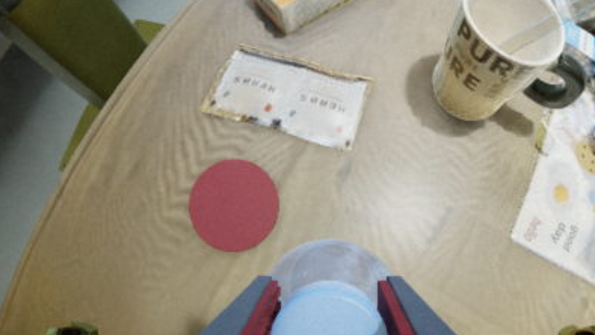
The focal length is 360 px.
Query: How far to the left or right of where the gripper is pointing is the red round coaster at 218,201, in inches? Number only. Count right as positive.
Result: -4.2
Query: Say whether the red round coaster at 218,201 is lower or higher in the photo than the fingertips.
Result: higher
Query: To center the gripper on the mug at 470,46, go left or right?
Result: right
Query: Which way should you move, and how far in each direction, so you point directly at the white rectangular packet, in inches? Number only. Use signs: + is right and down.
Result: (-1.6, -4.4)
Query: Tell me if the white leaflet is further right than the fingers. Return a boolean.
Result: true
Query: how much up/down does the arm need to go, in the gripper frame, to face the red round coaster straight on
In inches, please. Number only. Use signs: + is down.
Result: -0.5
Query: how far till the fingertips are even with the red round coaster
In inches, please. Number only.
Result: 8.5
